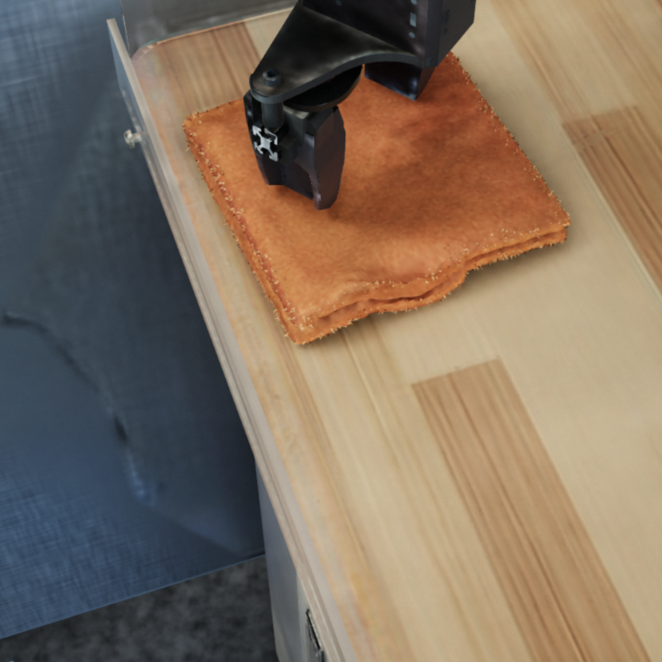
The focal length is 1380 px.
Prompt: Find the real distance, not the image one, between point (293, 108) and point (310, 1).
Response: 1.3 in.

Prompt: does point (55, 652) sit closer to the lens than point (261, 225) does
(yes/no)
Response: No.

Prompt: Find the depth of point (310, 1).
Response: 16.3 in.

